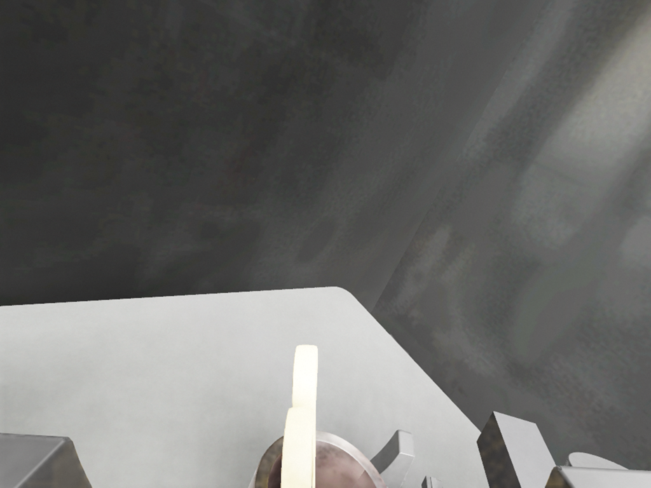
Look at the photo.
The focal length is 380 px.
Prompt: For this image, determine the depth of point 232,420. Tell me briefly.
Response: 13.4 inches.

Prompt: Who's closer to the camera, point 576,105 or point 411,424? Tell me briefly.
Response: Looks like point 411,424.

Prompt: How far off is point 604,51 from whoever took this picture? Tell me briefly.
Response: Depth: 35.9 inches.

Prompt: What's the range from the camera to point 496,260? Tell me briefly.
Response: I'd say 42.8 inches.

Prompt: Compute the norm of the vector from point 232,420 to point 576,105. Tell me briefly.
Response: Somewhere around 42.0 inches.

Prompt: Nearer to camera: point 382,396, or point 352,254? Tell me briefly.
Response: Point 382,396 is nearer.

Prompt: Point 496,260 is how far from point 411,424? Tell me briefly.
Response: Just about 31.0 inches.

